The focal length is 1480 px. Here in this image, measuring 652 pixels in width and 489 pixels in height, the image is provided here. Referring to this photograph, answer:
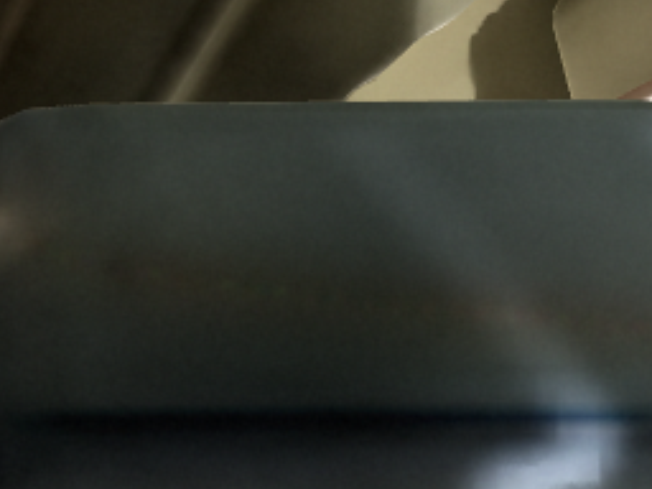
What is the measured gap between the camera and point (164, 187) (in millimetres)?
139

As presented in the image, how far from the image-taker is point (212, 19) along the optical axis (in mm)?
189

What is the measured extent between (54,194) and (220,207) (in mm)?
16

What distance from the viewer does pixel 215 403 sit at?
4.92 inches

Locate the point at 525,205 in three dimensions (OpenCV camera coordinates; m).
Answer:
(0.018, -0.004, 0.135)

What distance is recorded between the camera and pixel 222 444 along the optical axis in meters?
0.126

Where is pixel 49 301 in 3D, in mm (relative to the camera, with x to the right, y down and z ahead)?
(-24, 5, 132)

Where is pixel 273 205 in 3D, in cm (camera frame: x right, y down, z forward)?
(-0.5, -0.4, 13.7)

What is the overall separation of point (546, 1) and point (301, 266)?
0.891ft

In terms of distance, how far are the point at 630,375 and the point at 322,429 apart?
0.026 m

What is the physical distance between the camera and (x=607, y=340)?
0.413 ft

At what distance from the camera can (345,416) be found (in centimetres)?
12.4

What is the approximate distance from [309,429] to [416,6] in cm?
9.7

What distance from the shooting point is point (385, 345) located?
12.7 centimetres

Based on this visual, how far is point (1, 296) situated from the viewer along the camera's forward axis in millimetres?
134

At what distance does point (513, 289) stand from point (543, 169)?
1.4 centimetres

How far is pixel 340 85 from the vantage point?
21.8 cm
